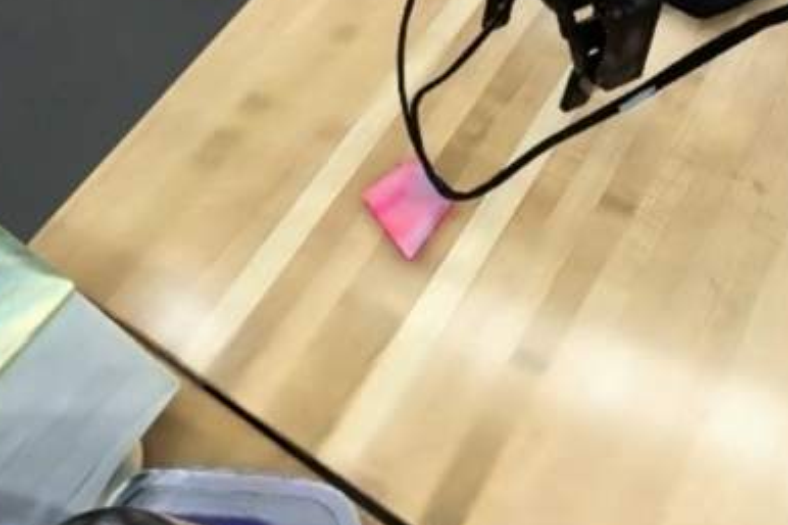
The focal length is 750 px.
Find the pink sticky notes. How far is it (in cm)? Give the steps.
Pixel: (407, 215)
Edge pixels: (388, 176), (432, 233)
Apparent size = sqrt((432 - 388)^2 + (233 - 176)^2) = 72 px
Actual size ≈ 6.1 cm
Distance from the camera = focal length * actual size / apparent size = 750 * 6.1 / 72 = 63.5 cm
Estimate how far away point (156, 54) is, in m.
2.06
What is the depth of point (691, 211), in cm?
57.6
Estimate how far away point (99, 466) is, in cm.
44.7
